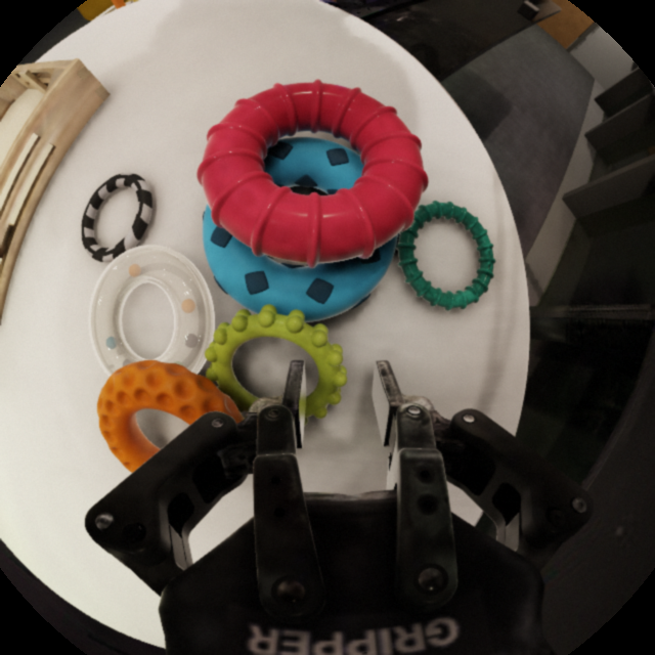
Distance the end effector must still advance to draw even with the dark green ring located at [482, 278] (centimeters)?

approx. 2.7 cm

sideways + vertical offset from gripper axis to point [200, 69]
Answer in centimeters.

left 10.3 cm, up 20.3 cm

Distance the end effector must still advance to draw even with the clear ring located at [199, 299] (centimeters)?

approx. 0.6 cm

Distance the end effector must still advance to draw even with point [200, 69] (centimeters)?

approx. 8.3 cm

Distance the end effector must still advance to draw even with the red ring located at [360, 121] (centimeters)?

approx. 0.6 cm

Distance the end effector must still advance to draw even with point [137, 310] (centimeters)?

approx. 1.9 cm

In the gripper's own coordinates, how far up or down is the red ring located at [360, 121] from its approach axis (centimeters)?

up 11.6 cm

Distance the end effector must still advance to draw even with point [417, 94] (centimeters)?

approx. 8.1 cm

